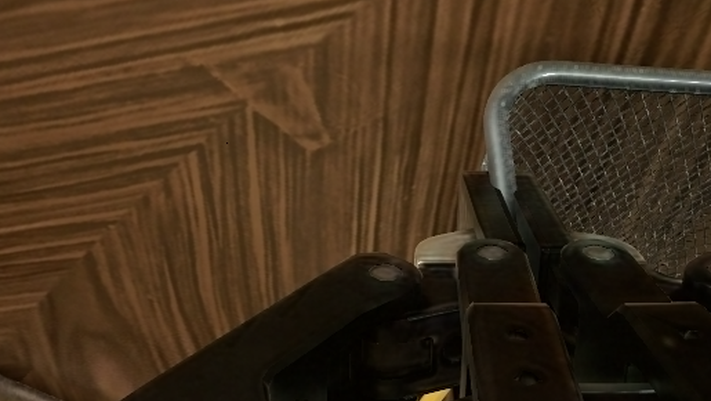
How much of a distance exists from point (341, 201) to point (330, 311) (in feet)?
0.46

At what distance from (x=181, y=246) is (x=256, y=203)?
0.03 meters

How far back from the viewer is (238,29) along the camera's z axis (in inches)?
7.90

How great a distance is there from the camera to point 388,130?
0.749 feet

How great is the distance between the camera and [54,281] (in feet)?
0.88

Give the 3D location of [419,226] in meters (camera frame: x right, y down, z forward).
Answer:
(0.022, 0.009, 0.259)

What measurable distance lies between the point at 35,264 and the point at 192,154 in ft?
0.25

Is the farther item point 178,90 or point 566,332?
point 178,90

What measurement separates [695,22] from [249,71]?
124 millimetres

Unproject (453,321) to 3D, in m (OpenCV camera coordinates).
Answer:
(0.016, 0.019, 0.121)

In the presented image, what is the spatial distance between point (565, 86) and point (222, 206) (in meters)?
0.12

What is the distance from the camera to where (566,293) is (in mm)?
126

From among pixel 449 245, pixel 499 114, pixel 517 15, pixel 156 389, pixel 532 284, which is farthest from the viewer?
pixel 517 15

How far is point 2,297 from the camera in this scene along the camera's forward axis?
27.2 cm

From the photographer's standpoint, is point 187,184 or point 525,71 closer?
point 525,71

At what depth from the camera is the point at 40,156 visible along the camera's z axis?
8.94 inches

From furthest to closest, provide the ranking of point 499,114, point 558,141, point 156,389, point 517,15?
point 558,141, point 517,15, point 499,114, point 156,389

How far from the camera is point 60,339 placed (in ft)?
0.95

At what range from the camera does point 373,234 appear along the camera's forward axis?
0.26 meters

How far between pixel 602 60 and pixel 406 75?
0.183ft

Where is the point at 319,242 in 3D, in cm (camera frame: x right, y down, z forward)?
(-1.2, 1.4, 26.1)

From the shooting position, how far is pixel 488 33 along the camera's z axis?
0.21 m

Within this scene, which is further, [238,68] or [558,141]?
[558,141]
